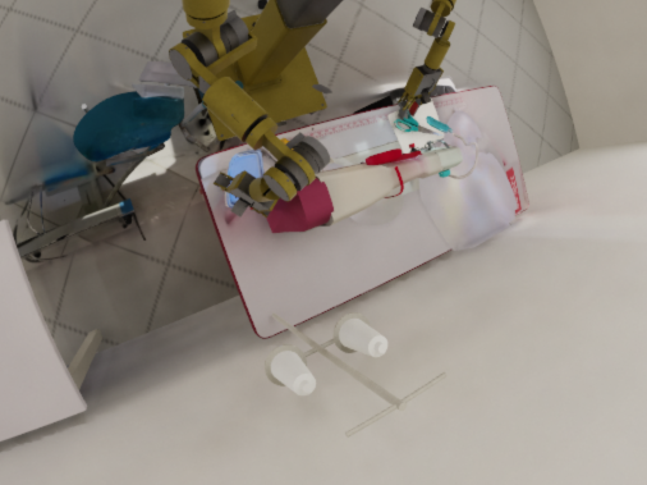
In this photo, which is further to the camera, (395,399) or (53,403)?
(53,403)

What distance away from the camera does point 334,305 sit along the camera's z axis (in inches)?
46.74

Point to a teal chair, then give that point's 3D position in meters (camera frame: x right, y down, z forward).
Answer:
(127,128), at (-0.680, -0.395, 1.212)

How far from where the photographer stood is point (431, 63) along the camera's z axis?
100.9cm

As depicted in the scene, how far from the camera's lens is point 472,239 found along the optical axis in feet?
4.524

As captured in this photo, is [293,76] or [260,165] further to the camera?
[293,76]

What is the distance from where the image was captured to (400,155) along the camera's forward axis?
0.965 metres

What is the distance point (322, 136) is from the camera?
1.149m

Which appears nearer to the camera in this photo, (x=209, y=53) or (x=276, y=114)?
(x=209, y=53)

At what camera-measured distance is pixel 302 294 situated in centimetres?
114.4

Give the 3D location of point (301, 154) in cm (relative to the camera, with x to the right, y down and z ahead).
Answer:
(-3.7, -14.4, 63.4)

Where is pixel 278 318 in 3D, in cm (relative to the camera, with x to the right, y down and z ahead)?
(-12.4, 20.6, 105.6)

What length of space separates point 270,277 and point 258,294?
0.060 metres

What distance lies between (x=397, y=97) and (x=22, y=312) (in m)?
1.620

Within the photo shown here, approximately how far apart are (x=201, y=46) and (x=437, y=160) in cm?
67.3

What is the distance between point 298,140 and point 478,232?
961 mm

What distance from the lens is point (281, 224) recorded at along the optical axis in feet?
3.341

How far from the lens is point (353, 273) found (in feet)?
3.965
